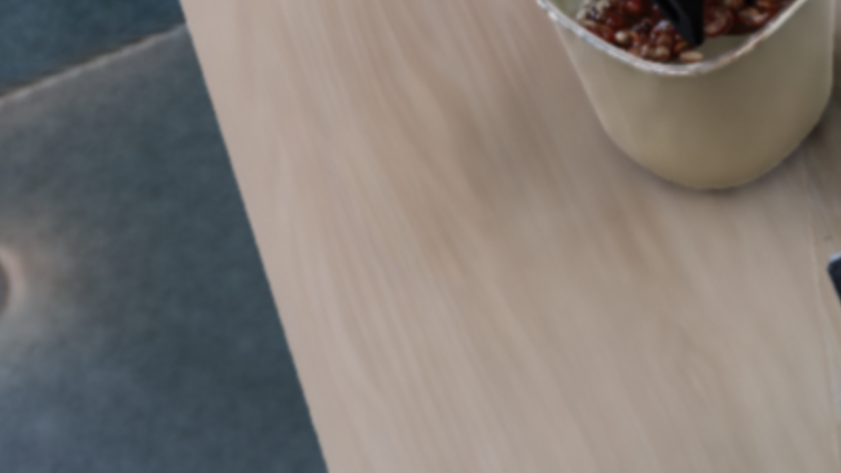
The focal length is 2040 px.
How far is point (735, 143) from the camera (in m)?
1.10
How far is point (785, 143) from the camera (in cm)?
113.0
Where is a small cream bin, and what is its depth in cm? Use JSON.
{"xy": [718, 145], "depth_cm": 109.8}
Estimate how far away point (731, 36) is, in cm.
108.4
